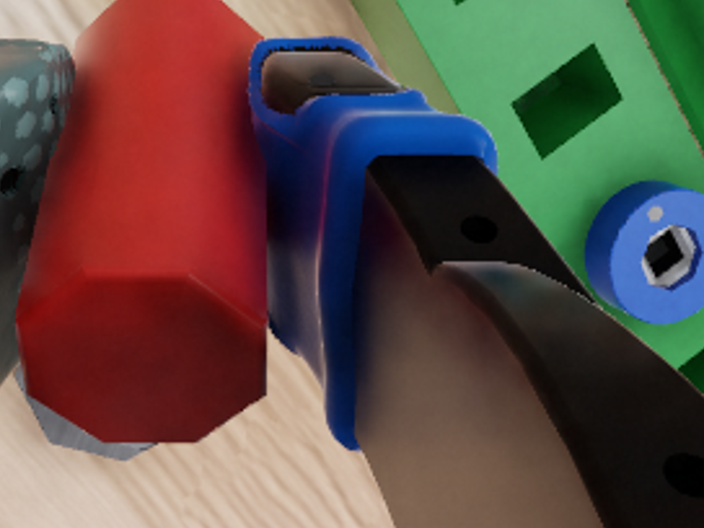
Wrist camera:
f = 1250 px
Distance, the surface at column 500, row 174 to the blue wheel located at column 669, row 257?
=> 4.8 centimeters
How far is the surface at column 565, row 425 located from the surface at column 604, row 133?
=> 23.8 centimeters
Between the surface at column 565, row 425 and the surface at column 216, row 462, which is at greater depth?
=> the surface at column 216, row 462
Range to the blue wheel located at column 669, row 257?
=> 30.4 centimeters
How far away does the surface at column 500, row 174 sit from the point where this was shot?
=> 28.7 centimeters
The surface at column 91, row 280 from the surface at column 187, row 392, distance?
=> 1.3 centimeters
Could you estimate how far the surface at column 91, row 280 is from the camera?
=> 8.8 centimeters
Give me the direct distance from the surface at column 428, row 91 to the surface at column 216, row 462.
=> 10.6 centimeters
